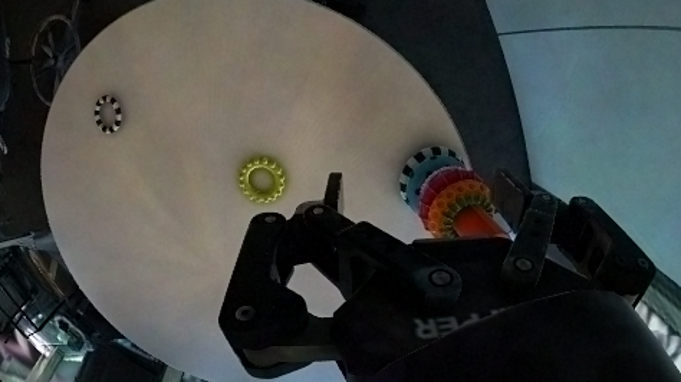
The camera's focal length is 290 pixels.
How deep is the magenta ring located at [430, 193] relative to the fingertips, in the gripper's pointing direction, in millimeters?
144 mm ahead.
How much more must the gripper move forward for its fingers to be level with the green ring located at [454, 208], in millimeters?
The green ring located at [454, 208] is 111 mm ahead.
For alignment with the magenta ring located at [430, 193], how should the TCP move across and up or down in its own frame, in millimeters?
In the gripper's frame, pointing the fingers straight at the magenta ring located at [430, 193] calls for a shift of 51 mm right and 89 mm down.
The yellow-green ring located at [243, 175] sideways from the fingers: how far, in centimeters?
I'd say 19.6 cm left.
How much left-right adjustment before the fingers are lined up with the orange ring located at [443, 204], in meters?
Estimate: 0.061 m right.
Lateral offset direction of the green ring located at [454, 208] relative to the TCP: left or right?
right
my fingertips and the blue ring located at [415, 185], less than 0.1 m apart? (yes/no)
no
